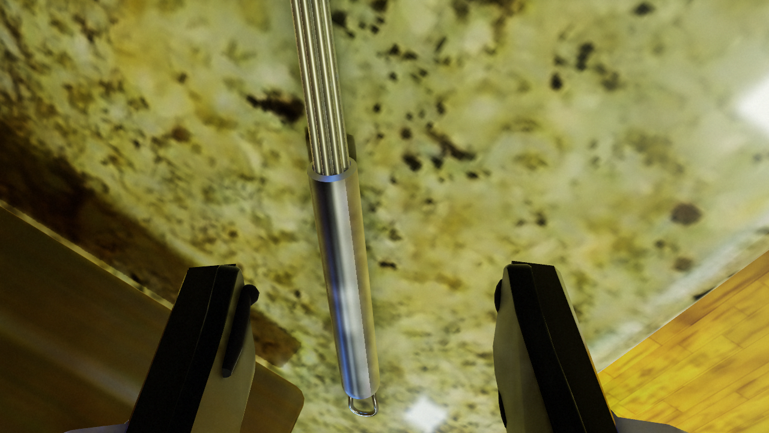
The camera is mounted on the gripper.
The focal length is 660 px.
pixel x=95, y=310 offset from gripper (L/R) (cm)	left by 11.6
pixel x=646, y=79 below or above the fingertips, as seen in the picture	above
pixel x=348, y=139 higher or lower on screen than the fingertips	higher
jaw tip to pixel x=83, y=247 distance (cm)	25.1
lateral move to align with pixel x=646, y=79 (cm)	right by 7.8
